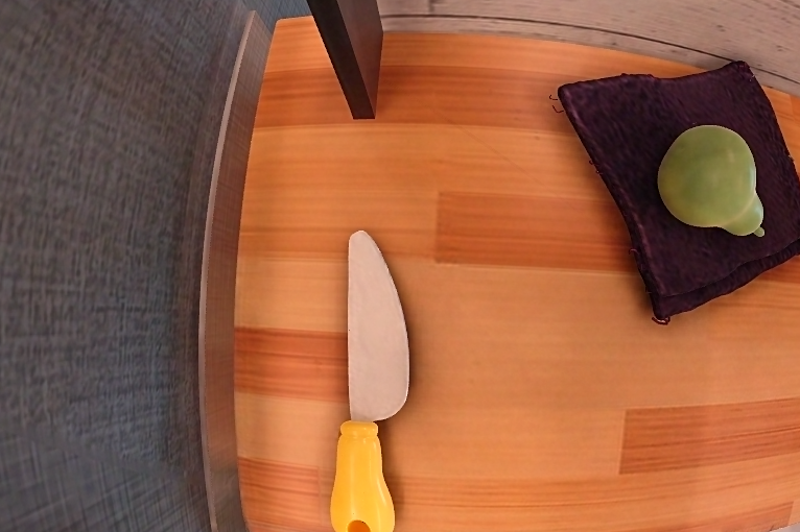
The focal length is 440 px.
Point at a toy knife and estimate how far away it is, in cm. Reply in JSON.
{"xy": [363, 496], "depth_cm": 15.7}
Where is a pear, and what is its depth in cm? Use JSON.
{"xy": [708, 169], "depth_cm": 12.9}
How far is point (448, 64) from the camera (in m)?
0.181
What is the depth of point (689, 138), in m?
0.138
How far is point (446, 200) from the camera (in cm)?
17.8
